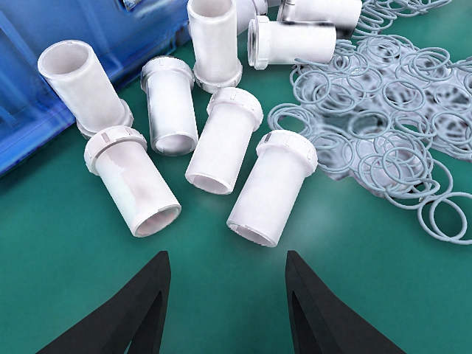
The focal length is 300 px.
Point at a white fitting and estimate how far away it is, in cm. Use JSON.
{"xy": [264, 214], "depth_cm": 12.4}
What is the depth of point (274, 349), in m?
0.124
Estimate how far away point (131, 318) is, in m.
0.079
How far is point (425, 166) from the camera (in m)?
0.153
